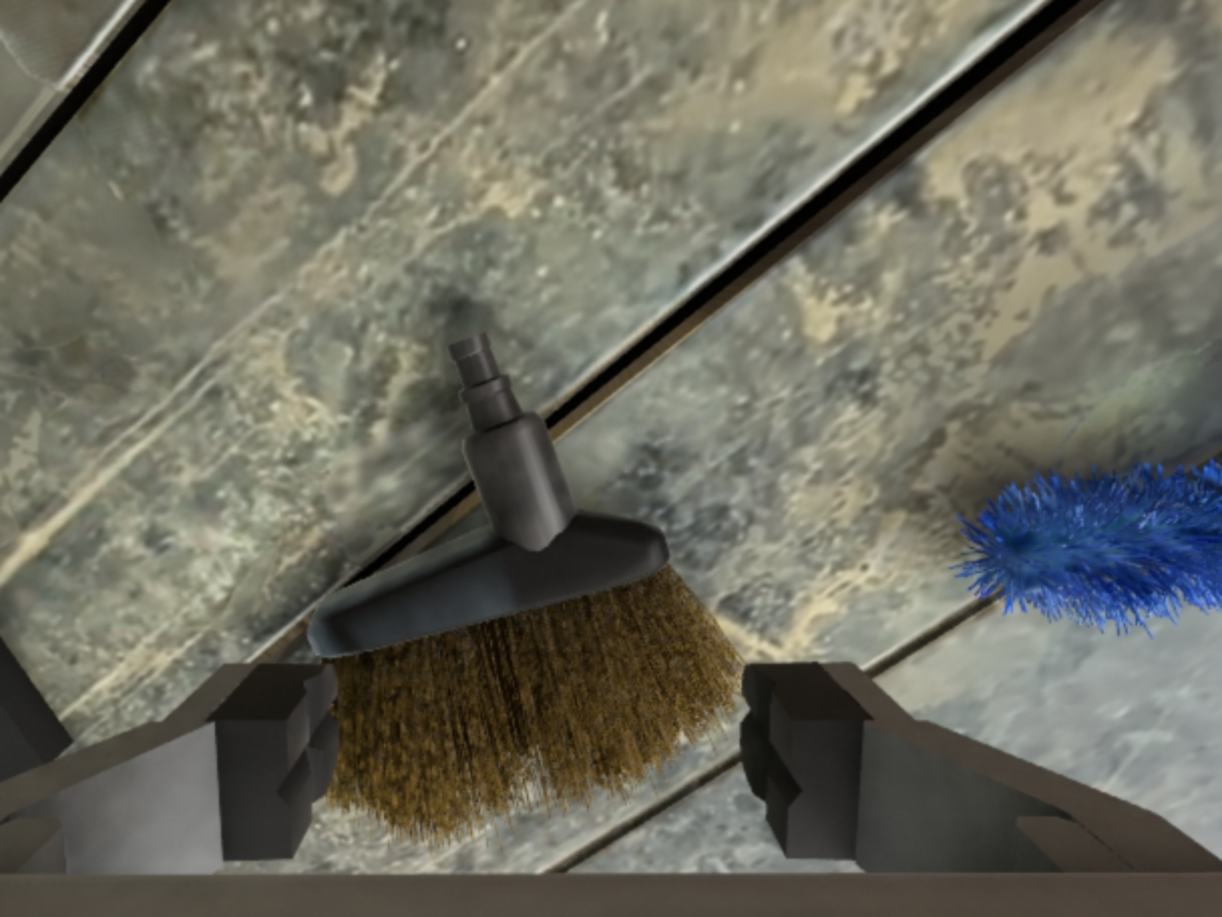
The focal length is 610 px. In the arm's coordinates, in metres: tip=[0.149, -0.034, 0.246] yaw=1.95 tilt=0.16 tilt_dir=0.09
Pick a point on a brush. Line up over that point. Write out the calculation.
Brush: at (573, 596)
Spot straight below the gripper: (559, 404)
Offset right in the picture ~ 0.007 m
Offset up in the picture ~ -0.052 m
Picture right, in the arm's axes = (cos(yaw), sin(yaw)) = (cos(1.95), sin(1.95)) = (-0.370, 0.929)
Picture up, in the arm's axes = (-sin(yaw), cos(yaw)) = (-0.929, -0.370)
Move = offset right * picture right + offset up * picture up = 0.007 * (-0.370, 0.929) + (-0.052) * (-0.929, -0.370) = (0.046, 0.026) m
Goal = tip + move = (0.149, -0.034) + (0.046, 0.026) = (0.195, -0.008) m
Length of the move = sqrt(0.046**2 + 0.026**2) = 0.053 m
Lined up to begin with (within 0.02 m)? 0.053 >= 0.02, so no
